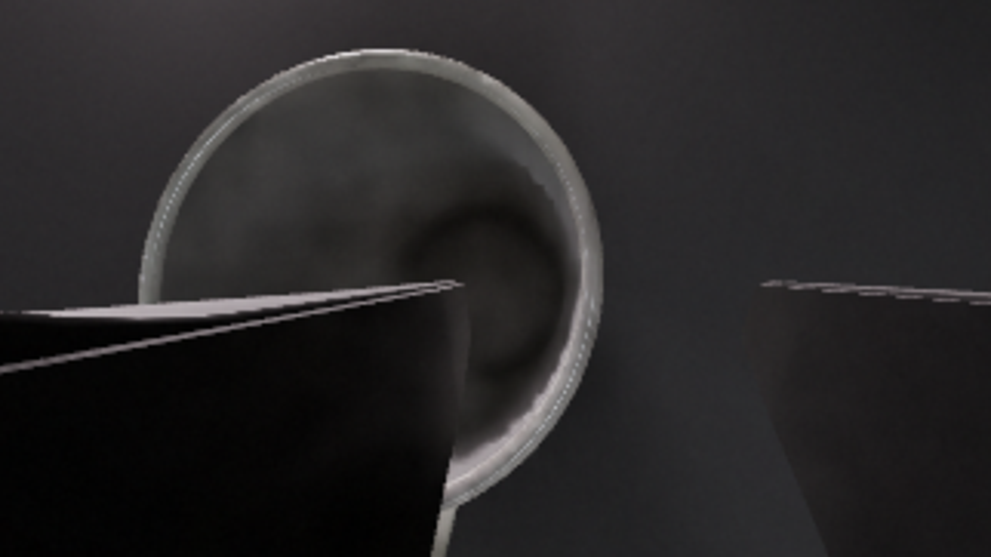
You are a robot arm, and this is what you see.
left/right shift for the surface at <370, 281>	7 cm to the left
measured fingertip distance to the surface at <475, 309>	14 cm
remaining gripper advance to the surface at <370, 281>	8 cm
